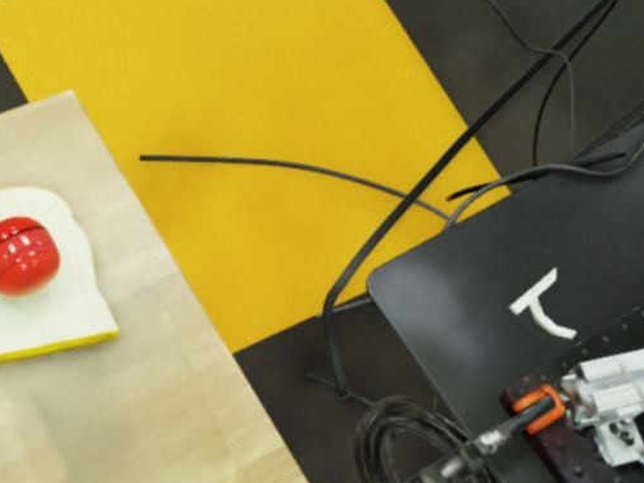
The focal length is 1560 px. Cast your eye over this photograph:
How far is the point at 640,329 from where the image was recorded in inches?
52.47

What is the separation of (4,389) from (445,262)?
392 mm

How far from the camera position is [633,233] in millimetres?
1395

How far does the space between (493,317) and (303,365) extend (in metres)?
0.77

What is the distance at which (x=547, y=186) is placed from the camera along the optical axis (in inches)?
54.56

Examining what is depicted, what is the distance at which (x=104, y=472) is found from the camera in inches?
44.48

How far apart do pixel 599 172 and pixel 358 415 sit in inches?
28.96

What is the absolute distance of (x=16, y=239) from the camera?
1109 mm

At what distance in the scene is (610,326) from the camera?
1323mm

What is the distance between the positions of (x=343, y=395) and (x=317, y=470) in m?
0.11

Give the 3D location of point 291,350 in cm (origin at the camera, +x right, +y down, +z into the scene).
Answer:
(-4.0, 14.3, 205.7)

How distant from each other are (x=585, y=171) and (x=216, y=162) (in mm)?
844

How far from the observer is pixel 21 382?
1140mm

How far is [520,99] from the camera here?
2.39 meters

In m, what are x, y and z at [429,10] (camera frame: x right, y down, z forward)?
(0.164, -0.352, 2.405)

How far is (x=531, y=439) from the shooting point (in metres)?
1.26

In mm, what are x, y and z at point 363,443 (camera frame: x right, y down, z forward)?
(38, 183, 1404)

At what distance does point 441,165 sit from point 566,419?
102.8cm
